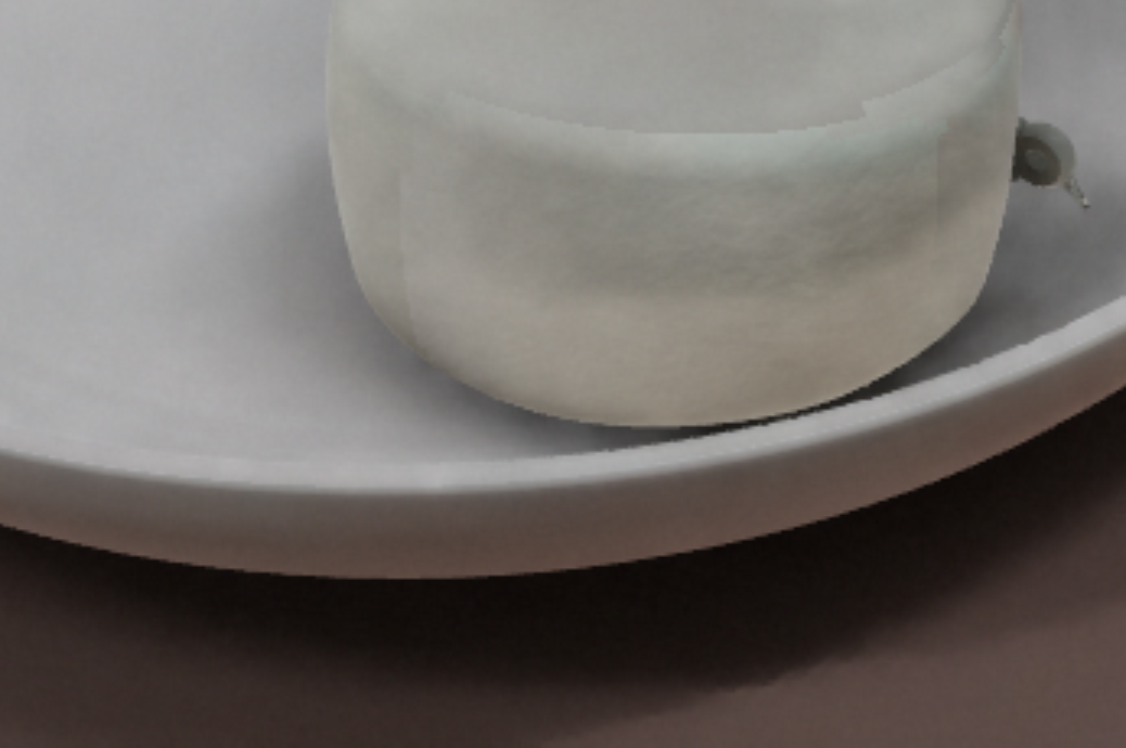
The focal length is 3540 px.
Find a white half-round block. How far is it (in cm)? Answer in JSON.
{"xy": [769, 154], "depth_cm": 29.5}
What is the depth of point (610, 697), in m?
0.297
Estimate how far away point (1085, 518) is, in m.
0.313
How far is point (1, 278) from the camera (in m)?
0.338
